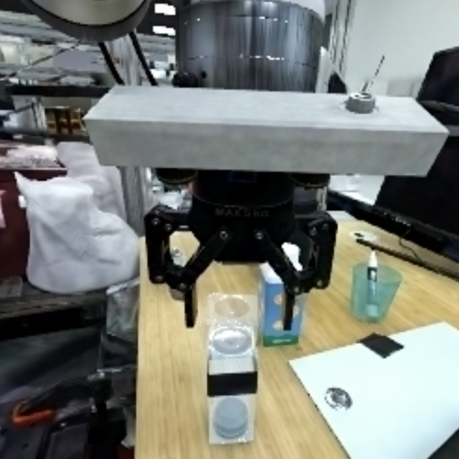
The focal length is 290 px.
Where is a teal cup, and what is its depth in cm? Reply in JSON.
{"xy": [364, 293], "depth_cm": 46.8}
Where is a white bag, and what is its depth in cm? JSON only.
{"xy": [60, 213], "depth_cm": 73.6}
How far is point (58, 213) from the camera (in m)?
0.734
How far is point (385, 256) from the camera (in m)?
0.752
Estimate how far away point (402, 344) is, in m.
0.435
